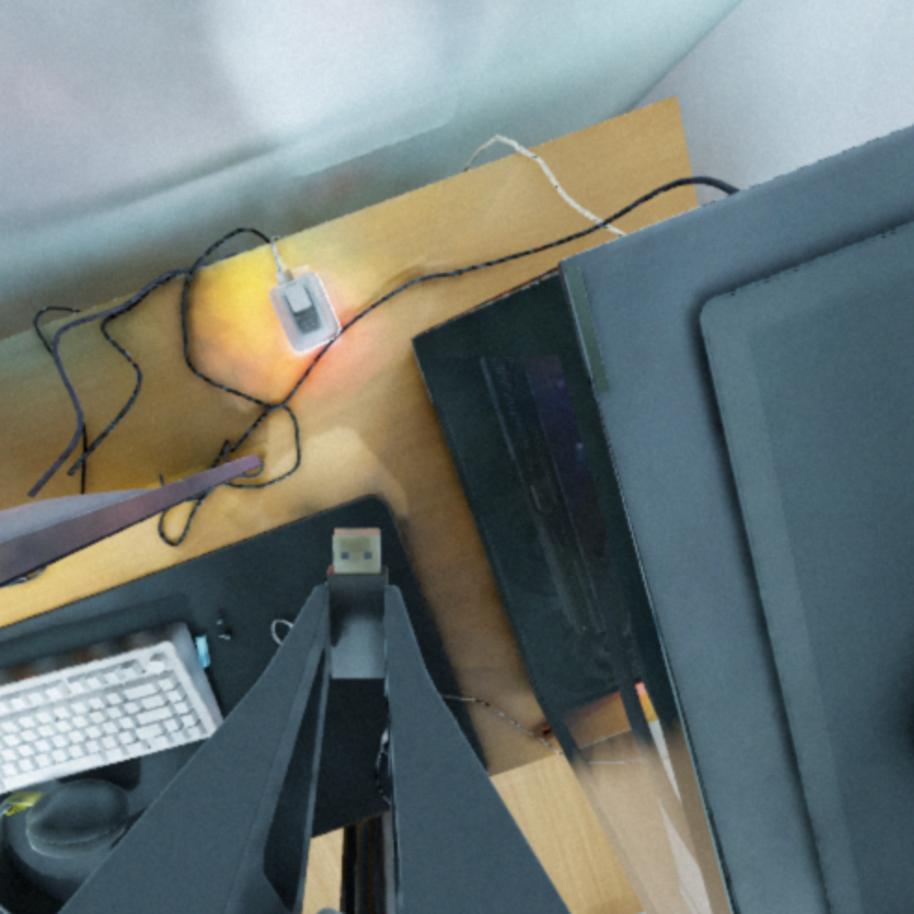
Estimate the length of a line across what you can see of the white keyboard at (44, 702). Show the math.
Physical size ≈ 13.5 cm
Edge pixels: (33, 661), (64, 776)
Apparent size = √((64 - 33)² + (776 - 661)²) = 119 px
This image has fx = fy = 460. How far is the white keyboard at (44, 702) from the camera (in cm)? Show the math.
Distance from the camera = focal length × physical size / apparent size = 460 × 13.5 / 119 = 52.2 cm
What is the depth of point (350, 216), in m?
0.445
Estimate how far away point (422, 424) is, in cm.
48.8
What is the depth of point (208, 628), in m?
0.516
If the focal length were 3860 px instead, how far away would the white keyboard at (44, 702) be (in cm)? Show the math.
Distance from the camera = focal length × physical size / apparent size = 3860 × 13.5 / 119 = 437.9 cm
